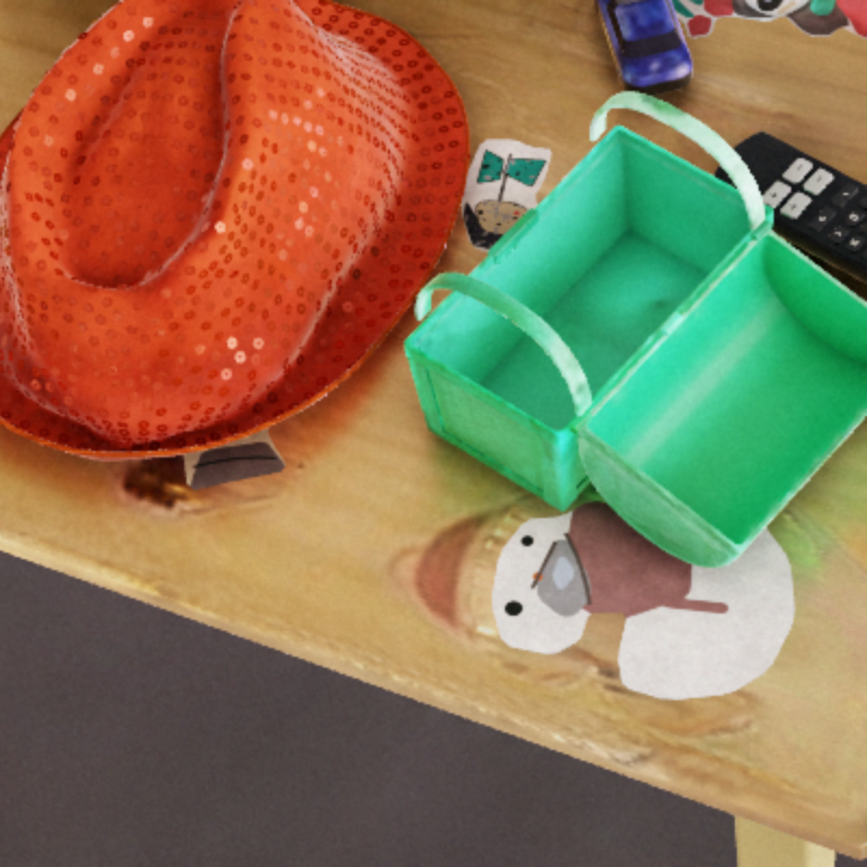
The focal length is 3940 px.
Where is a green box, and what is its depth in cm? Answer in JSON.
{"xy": [620, 376], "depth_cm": 150.5}
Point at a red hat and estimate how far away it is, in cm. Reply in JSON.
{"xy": [85, 259], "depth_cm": 156.1}
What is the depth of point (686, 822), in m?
2.044
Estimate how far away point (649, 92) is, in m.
1.651
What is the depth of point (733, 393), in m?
1.547
